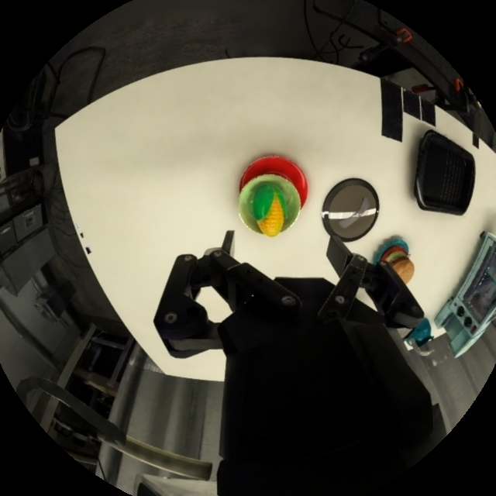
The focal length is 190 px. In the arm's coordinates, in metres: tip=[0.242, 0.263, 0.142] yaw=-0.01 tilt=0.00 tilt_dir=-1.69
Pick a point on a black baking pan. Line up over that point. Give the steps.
Black baking pan: pixel (439, 176)
Where the gripper would land: (273, 213)
Offset right in the picture ≈ 0.358 m
Offset up in the picture ≈ 0.109 m
Picture right, in the arm's axes = (cos(yaw), sin(yaw)) = (cos(-0.01), sin(-0.01)) = (1.000, -0.010)
Picture up, in the arm's axes = (-sin(yaw), cos(yaw)) = (0.010, 1.000)
Move = offset right × picture right + offset up × picture up = 0.358 × (1.000, -0.010) + 0.109 × (0.010, 1.000) = (0.359, 0.105) m
Goal = tip + move = (0.242, 0.263) + (0.359, 0.105) = (0.601, 0.368) m
Distance to move = √(0.359² + 0.105²) = 0.374 m
Lined up before moving (within 0.02 m)? 0.374 ≥ 0.02, so no
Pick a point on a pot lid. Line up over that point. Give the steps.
Pot lid: pixel (342, 221)
Where the gripper would land: (273, 213)
Offset right in the picture ≈ 0.119 m
Offset up in the picture ≈ -0.017 m
Picture right, in the arm's axes = (cos(yaw), sin(yaw)) = (cos(-0.01), sin(-0.01)) = (1.000, -0.010)
Picture up, in the arm's axes = (-sin(yaw), cos(yaw)) = (0.010, 1.000)
Move = offset right × picture right + offset up × picture up = 0.119 × (1.000, -0.010) + (-0.017) × (0.010, 1.000) = (0.119, -0.018) m
Goal = tip + move = (0.242, 0.263) + (0.119, -0.018) = (0.361, 0.245) m
Distance to move = √(0.119² + (-0.018)²) = 0.120 m
Lined up before moving (within 0.02 m)? 0.120 ≥ 0.02, so no
